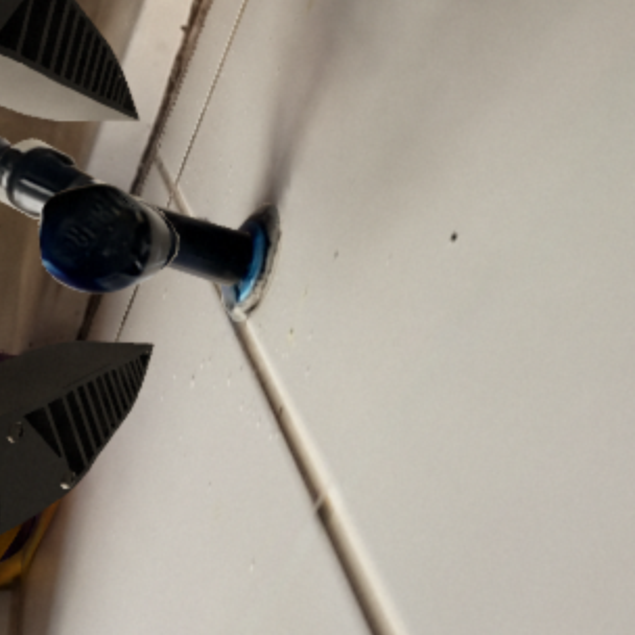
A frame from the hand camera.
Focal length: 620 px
Any idea how far the surface at (349, 163) is from the tap knob seen at (118, 234) (centimeters)? Tell me briefly. approx 7.0 cm
Give the depth of the surface at (429, 32) relative to the camera. In centimeters, please. Tell me briefly. The depth is 16.7 cm.
Determine whether the surface at (345, 65) or the tap knob seen at (118, 234) is closer to the camera. Tell me briefly. Going with the tap knob seen at (118, 234).
Can you tell how far the surface at (195, 502) is from the camera (centimeters)? Tell me briefly. The camera is 23.4 cm from the surface at (195, 502).
